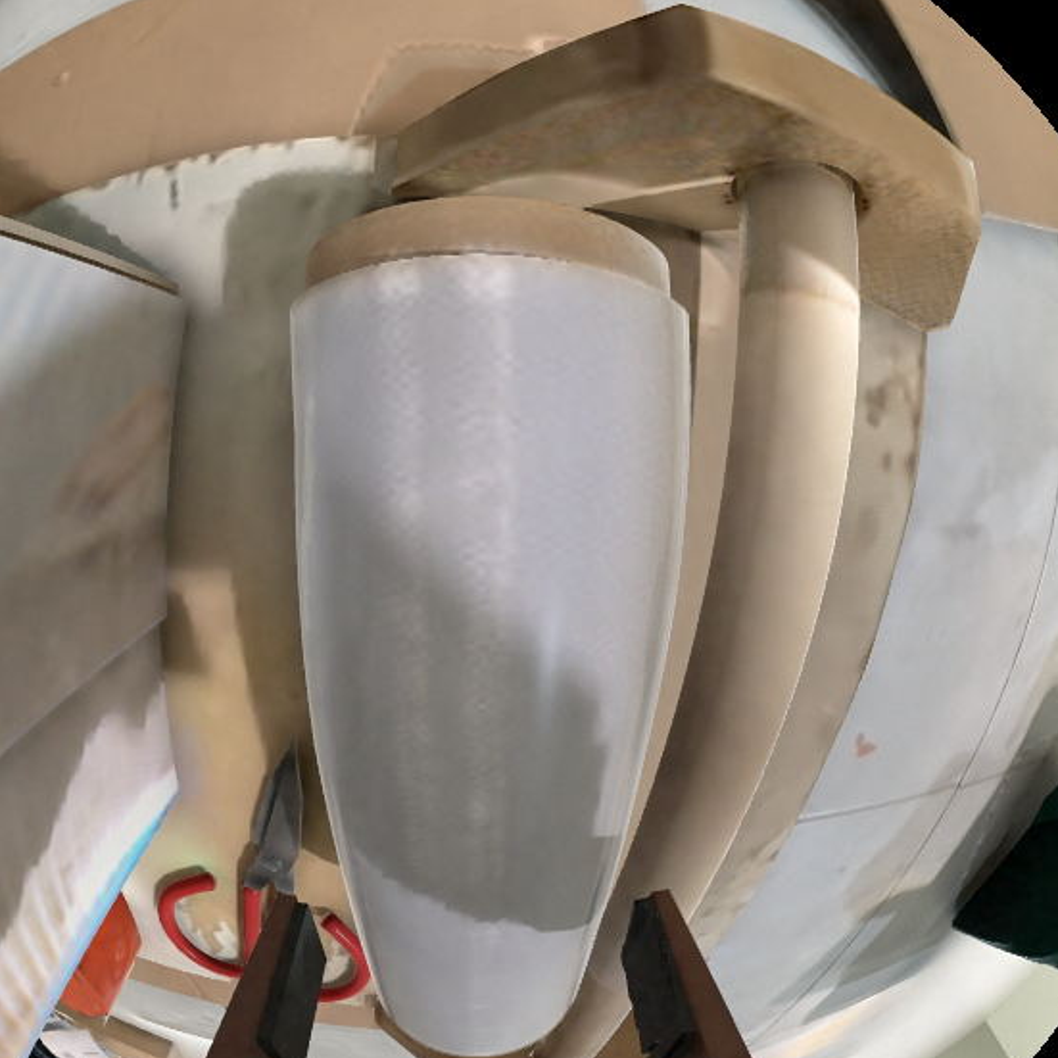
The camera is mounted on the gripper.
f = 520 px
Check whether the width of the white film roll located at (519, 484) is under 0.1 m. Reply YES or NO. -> YES
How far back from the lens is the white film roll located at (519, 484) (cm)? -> 6.3 cm
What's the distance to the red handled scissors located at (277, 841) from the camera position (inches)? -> 6.8 in
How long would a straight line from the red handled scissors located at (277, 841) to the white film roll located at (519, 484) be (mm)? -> 176 mm
